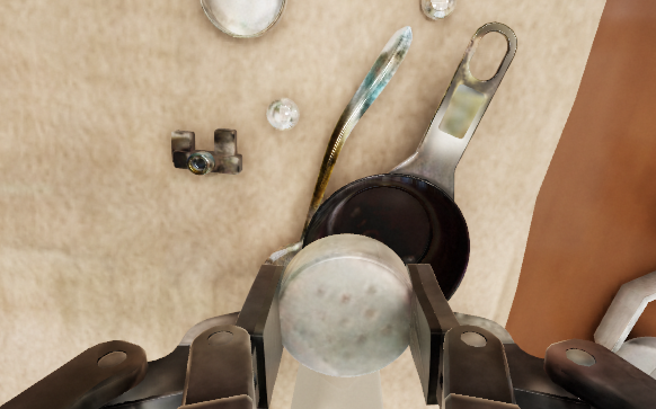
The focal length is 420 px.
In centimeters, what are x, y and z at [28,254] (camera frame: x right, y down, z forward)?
(-19.0, 3.2, 27.9)

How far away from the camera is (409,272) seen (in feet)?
0.402

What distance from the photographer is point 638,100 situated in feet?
0.768

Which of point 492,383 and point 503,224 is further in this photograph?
point 503,224

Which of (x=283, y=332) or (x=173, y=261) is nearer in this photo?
(x=283, y=332)

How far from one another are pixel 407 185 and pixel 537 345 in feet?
0.498

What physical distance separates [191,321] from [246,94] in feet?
0.508

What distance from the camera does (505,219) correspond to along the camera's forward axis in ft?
0.844

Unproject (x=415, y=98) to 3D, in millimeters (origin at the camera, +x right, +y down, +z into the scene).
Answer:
(50, -60, 239)

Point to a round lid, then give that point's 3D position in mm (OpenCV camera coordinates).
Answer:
(236,8), at (-48, -104, 226)

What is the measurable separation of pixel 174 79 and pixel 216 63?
0.026 m

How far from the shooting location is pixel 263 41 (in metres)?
0.233

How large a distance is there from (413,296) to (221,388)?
5.8 cm

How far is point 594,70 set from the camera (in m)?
0.231

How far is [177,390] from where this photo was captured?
0.082 meters

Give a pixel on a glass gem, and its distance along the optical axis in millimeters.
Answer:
(436, 1), 215 millimeters

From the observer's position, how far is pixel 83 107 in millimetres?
249

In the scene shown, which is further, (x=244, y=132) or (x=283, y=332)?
(x=244, y=132)

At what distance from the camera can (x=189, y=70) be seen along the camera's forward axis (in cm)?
24.0
